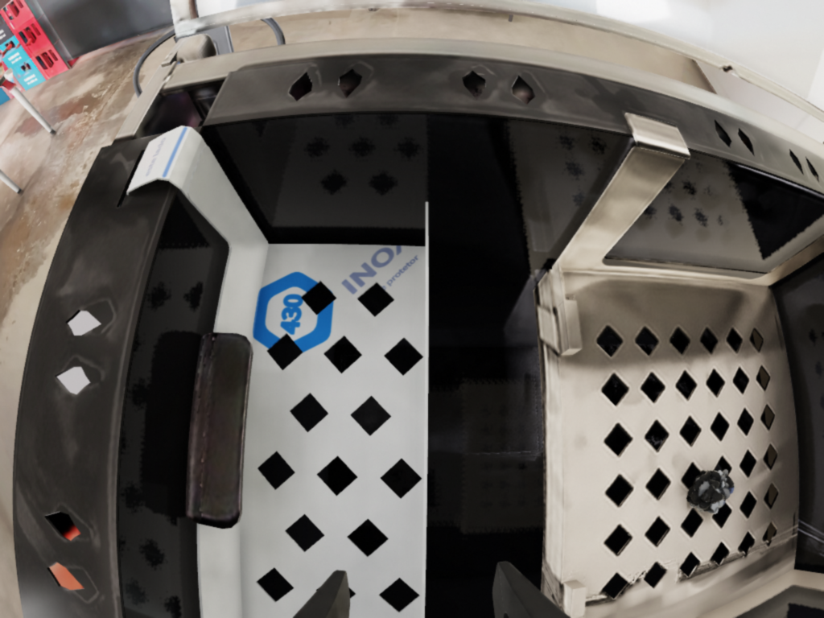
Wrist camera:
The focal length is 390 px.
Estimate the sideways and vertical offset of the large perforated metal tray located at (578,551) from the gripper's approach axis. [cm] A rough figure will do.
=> It's 9 centimeters right and 7 centimeters down.
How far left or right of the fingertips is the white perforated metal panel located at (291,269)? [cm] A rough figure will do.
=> Something like 7 centimeters left.
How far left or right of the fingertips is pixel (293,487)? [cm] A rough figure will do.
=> Something like 6 centimeters left.
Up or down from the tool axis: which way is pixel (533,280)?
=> Shift up.
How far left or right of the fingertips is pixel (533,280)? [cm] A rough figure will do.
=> Something like 8 centimeters right.
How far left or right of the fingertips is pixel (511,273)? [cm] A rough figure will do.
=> Something like 6 centimeters right.
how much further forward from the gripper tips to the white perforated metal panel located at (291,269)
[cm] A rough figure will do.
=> 12 centimeters from the fingertips.
